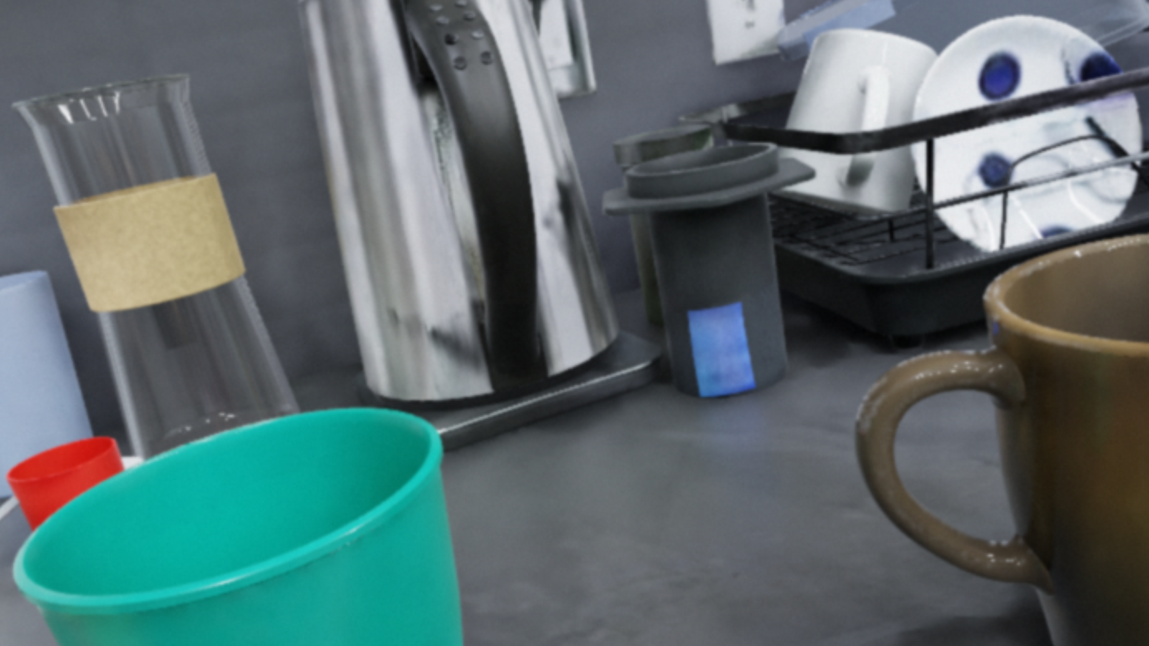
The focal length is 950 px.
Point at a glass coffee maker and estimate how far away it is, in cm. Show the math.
Pixel: (215, 334)
Endpoints: (81, 283), (233, 233)
Apparent size = √((233 - 81)² + (283 - 233)²) = 160 px
True size ≈ 8.4 cm
Depth = focal length × true size / apparent size = 950 × 8.4 / 160 = 49.9 cm
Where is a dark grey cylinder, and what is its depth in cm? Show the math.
Pixel: (698, 304)
Endpoints: (701, 149), (746, 394)
Apparent size = √((746 - 701)² + (394 - 149)²) = 249 px
True size ≈ 14.0 cm
Depth = focal length × true size / apparent size = 950 × 14.0 / 249 = 53.4 cm
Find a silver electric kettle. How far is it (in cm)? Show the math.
Pixel: (480, 281)
Endpoints: (334, 213), (572, 154)
Apparent size = √((572 - 334)² + (213 - 154)²) = 245 px
True size ≈ 13.4 cm
Depth = focal length × true size / apparent size = 950 × 13.4 / 245 = 52.0 cm
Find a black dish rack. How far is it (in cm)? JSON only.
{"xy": [1095, 90], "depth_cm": 46.8}
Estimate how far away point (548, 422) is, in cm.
51.8
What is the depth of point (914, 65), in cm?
54.9
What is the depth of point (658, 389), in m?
0.54
